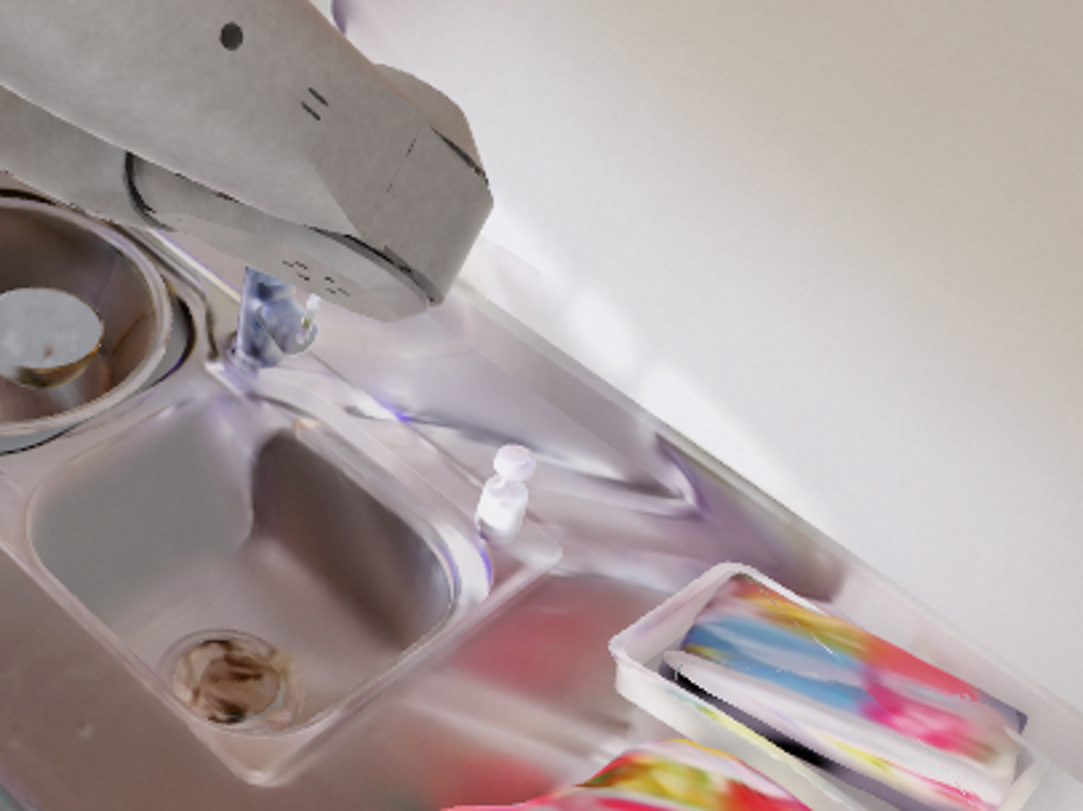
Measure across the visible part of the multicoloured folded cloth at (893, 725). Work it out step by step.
True size ≈ 23.5 cm
Edge pixels: (691, 624), (1010, 784)
Apparent size = √((1010 - 691)² + (784 - 624)²) = 357 px
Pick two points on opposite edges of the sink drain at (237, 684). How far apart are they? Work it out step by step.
True size ≈ 6.5 cm
Edge pixels: (200, 684), (279, 684)
Apparent size = 279 - 200 = 79 px
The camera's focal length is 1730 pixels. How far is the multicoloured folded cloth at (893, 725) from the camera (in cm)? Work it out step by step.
Depth = focal length × true size / apparent size = 1730 × 23.5 / 357 = 113.9 cm
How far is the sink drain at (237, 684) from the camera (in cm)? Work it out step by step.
Depth = focal length × true size / apparent size = 1730 × 6.5 / 79 = 142.3 cm
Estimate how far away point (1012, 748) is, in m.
1.213
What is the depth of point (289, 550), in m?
1.505
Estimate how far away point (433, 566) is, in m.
1.377
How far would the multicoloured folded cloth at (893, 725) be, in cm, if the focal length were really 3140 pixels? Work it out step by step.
Depth = focal length × true size / apparent size = 3140 × 23.5 / 357 = 206.7 cm
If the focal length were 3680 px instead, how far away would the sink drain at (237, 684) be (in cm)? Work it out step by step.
Depth = focal length × true size / apparent size = 3680 × 6.5 / 79 = 302.8 cm
